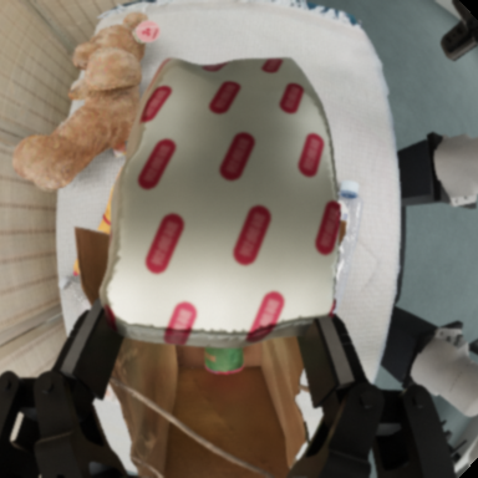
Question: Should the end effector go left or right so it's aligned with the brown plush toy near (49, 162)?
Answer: Left, as far as I can tell.

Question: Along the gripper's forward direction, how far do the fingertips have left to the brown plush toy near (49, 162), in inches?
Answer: The brown plush toy near (49, 162) is 7.7 inches ahead.

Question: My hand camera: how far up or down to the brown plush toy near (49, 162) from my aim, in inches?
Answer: That's 1.6 inches up, gripper frame.

